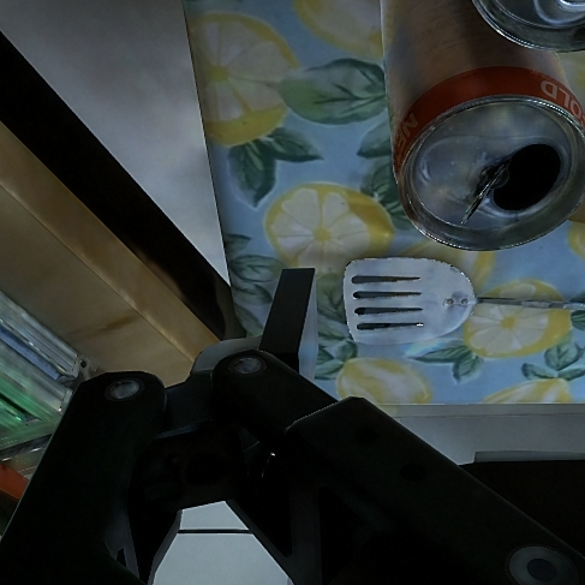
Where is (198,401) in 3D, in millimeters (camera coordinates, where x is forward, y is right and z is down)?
(118, -15, 17)

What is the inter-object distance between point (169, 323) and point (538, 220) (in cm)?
24.8

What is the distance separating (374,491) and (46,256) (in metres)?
0.304

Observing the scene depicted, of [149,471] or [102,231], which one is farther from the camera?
[102,231]

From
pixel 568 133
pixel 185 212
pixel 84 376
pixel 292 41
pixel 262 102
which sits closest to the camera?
pixel 568 133

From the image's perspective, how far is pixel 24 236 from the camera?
34.7cm

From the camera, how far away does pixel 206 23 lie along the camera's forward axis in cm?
32.7

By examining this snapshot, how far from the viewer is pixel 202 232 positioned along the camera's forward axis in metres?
1.476

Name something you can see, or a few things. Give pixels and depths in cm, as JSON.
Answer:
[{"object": "slotted turner", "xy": [445, 281], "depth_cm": 44.1}]

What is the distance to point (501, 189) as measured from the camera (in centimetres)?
21.2

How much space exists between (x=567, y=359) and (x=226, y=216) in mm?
266

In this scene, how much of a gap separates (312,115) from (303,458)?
0.948ft

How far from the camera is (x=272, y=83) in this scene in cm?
34.9

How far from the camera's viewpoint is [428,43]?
0.202 metres

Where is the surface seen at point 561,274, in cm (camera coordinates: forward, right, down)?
(43.6, 16.9, -1.1)

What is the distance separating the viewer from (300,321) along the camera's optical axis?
134 mm

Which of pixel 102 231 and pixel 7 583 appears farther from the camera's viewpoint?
pixel 102 231

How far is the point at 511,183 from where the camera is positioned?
8.40 inches
